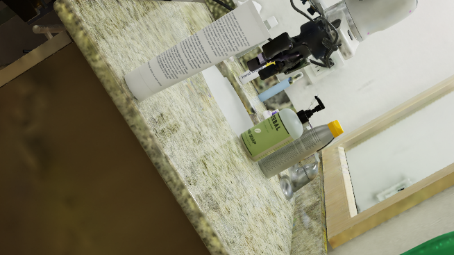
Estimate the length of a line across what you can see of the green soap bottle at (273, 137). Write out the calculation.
True span ~ 6.8 cm
Edge pixels: (263, 120), (279, 148)
Apparent span = sqrt((279 - 263)**2 + (148 - 120)**2) = 32 px
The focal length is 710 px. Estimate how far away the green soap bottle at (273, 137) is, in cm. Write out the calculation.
Distance = focal length * true span / apparent span = 710 * 6.8 / 32 = 150.9 cm
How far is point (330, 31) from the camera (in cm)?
132.4
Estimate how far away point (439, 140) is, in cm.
155.5
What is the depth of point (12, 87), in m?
0.96
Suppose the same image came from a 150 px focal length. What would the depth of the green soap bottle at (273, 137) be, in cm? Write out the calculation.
Distance = focal length * true span / apparent span = 150 * 6.8 / 32 = 31.9 cm
